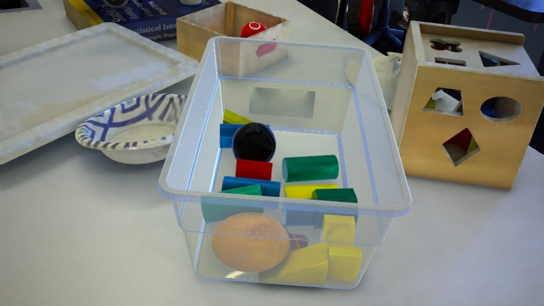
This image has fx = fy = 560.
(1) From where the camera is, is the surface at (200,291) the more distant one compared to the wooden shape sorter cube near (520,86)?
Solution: no
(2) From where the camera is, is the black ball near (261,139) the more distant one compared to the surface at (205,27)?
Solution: no
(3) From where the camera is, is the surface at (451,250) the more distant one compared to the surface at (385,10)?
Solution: no
